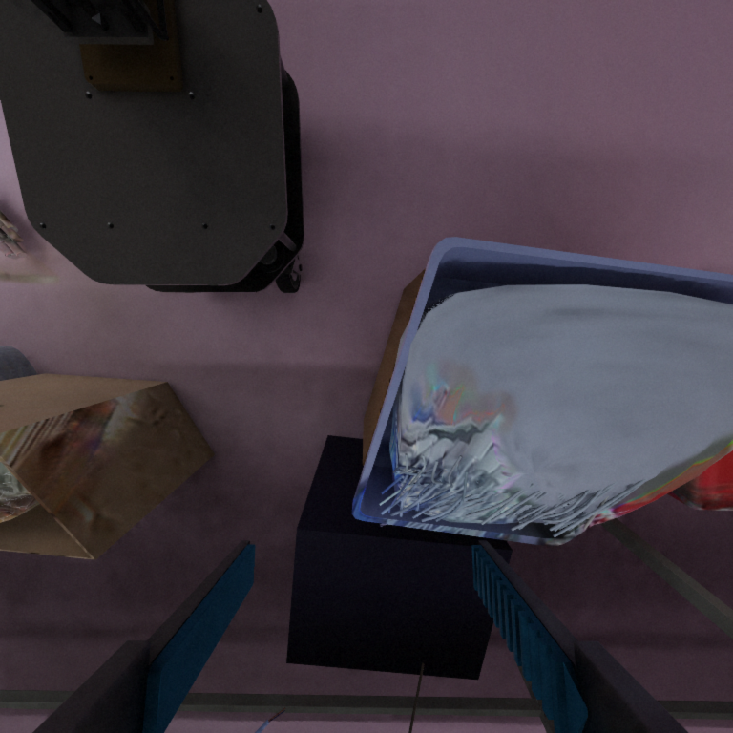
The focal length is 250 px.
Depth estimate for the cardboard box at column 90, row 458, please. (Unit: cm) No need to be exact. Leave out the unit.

66

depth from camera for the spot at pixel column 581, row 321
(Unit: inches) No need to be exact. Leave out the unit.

16

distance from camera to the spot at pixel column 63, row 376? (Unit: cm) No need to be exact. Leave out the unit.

96

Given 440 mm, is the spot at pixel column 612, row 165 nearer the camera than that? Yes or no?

no

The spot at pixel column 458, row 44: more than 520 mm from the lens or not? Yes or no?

yes

